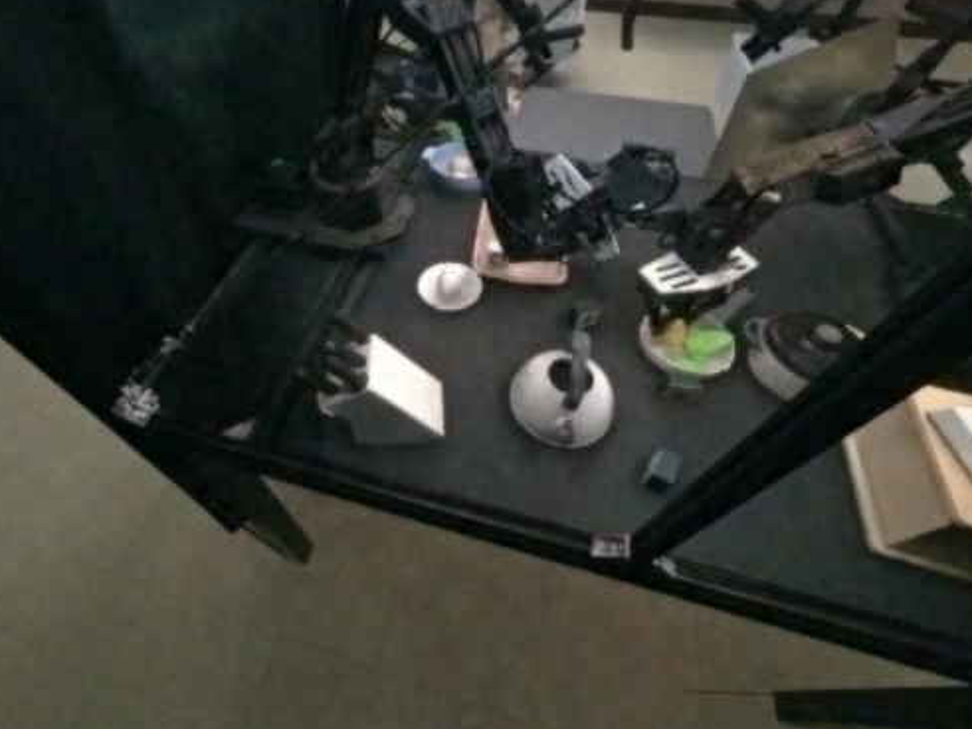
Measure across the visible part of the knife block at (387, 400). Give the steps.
Physical span: about 11.1 cm
Endpoints: (352, 434), (423, 368)
Span in the image = sqrt((423 - 352)^2 + (434 - 368)^2) = 97 px
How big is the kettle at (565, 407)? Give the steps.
Physical span: about 12.0 cm
Endpoints: (541, 352), (583, 447)
Span in the image = sqrt((583 - 541)^2 + (447 - 352)^2) = 104 px
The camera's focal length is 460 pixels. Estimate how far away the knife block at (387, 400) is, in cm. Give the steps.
Distance = focal length * physical span / span in the image = 460 * 11.1 / 97 = 52.6 cm
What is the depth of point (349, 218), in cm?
73.5
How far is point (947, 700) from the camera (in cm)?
65.0
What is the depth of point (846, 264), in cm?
75.3
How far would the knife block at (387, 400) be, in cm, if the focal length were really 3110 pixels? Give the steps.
Distance = focal length * physical span / span in the image = 3110 * 11.1 / 97 = 355.9 cm
